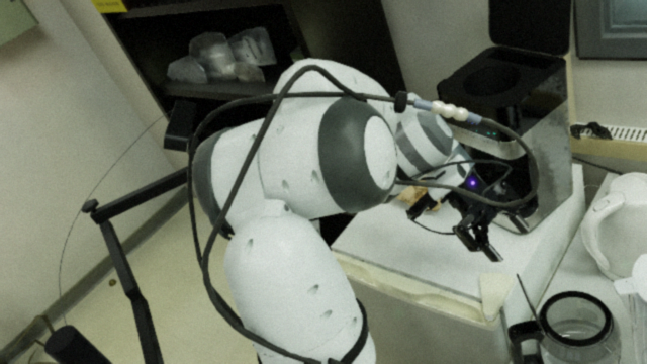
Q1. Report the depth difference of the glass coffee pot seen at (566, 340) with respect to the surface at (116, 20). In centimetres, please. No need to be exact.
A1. roughly -83 cm

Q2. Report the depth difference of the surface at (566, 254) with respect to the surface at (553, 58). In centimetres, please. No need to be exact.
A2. roughly 21 cm

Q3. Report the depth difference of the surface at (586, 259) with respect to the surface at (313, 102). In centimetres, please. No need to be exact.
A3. roughly 70 cm

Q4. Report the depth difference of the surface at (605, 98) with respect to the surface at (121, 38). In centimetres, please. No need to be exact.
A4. roughly -45 cm

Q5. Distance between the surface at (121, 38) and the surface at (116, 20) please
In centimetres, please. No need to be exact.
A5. roughly 7 cm

